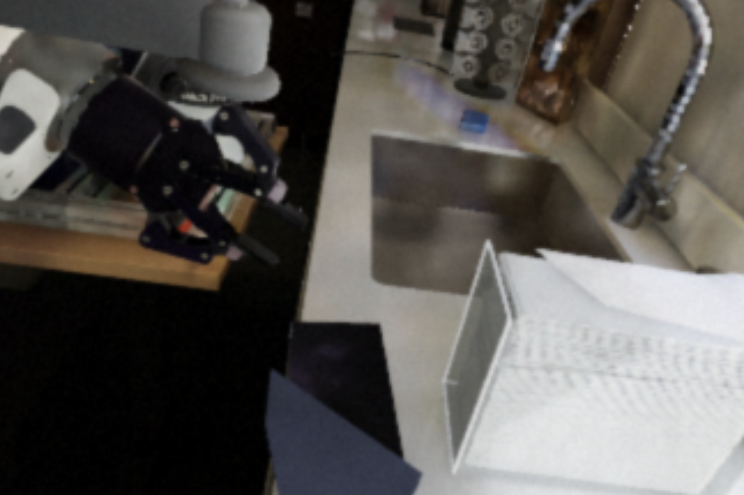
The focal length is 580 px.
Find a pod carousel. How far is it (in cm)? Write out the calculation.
Pixel: (489, 5)
Edge pixels: (461, 16), (534, 33)
Size in pixels = sqrt((534 - 461)^2 + (33 - 16)^2) = 75 px
Actual size: about 18.7 cm
Depth = focal length * actual size / size in pixels = 580 * 18.7 / 75 = 144.6 cm
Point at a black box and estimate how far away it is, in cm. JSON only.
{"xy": [339, 385], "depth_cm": 48.3}
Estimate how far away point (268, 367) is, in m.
1.76
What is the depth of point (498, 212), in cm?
131.1
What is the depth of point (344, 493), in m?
0.39
